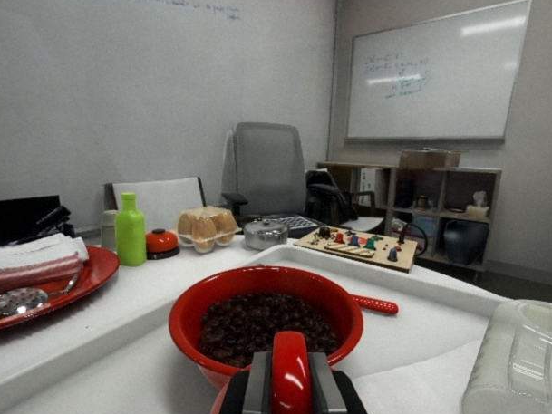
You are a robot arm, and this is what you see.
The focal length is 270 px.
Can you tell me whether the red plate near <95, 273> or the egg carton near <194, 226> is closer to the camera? the red plate
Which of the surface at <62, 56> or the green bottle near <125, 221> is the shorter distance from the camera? the green bottle near <125, 221>
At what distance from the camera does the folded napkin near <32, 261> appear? 0.387 meters
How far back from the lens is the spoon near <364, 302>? 0.333 meters
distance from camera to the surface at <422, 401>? 0.203 meters
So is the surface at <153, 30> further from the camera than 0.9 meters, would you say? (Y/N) Y
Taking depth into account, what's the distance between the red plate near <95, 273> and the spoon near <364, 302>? 0.373 meters
